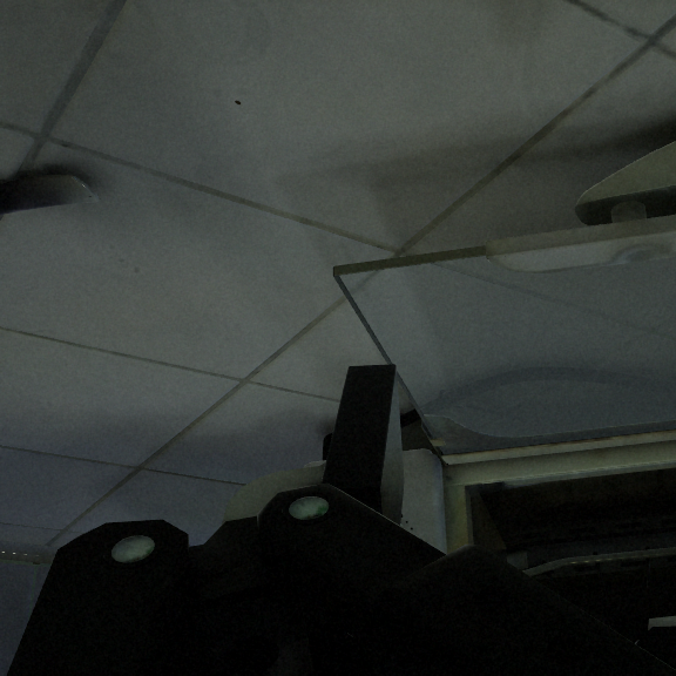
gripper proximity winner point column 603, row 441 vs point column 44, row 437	point column 603, row 441
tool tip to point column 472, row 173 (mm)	135
